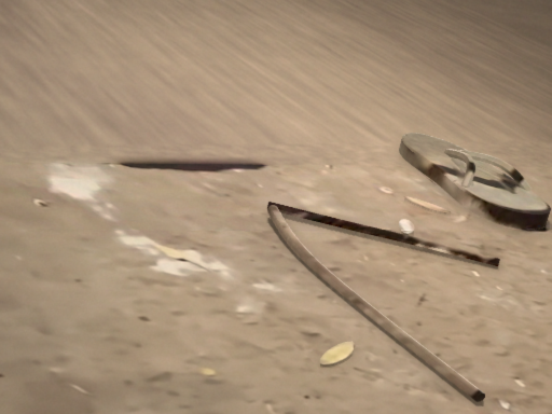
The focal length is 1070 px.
(1) Guess how far the dark twig near (290, 212) is from the lens. Give it in m.
Solution: 1.27
(2) Guess how far the green sandal near (484, 181) is from the lens. Give it in m.
Solution: 1.47
(3) Guess how far the wooden stick near (400, 335) is from the lens. Give it in m.
Solution: 1.05
(4) Guess how far the dry leaf near (341, 354) is from the lens. Give it in m.
Solution: 1.01
(5) Guess how far point (354, 346) is from the lens. Give it in m.
Solution: 1.03
(6) Guess how far point (405, 138) is from the lens. Give it in m.
Solution: 1.57
(7) Which is nearer to the camera, would you say: point (337, 279) or point (496, 208)?
Solution: point (337, 279)
(8) Now find how far the wooden stick near (400, 335) is from the dry leaf near (341, 354). Give it in m.
Solution: 0.08
